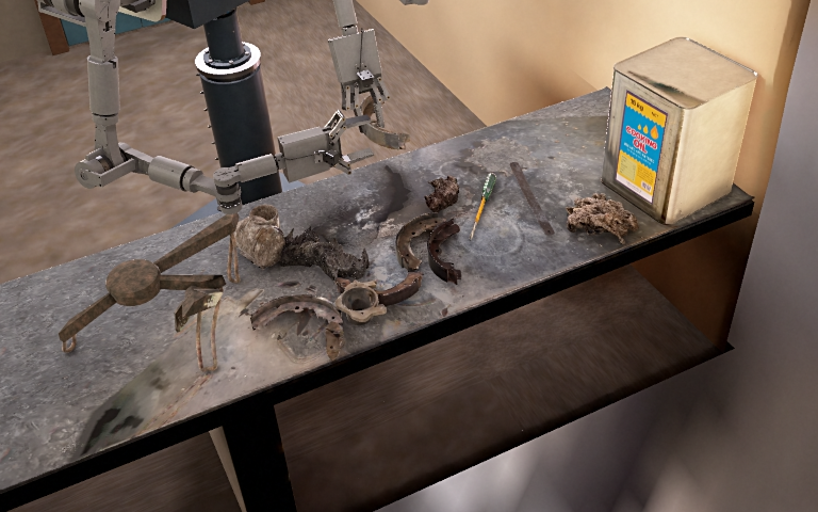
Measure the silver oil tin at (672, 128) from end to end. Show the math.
Actual size ≈ 44.0 cm
Opposite edges: (651, 218), (693, 39)
Size in pixels = √((693 − 651)² + (218 − 39)²) = 184 px
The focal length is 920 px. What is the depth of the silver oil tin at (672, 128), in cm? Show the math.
Distance from the camera = focal length × actual size / size in pixels = 920 × 44.0 / 184 = 220.0 cm
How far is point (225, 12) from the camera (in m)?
2.14
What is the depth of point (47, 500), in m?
2.35
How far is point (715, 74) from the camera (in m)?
2.11
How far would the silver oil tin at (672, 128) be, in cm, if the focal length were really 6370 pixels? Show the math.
Distance from the camera = focal length × actual size / size in pixels = 6370 × 44.0 / 184 = 1523.3 cm
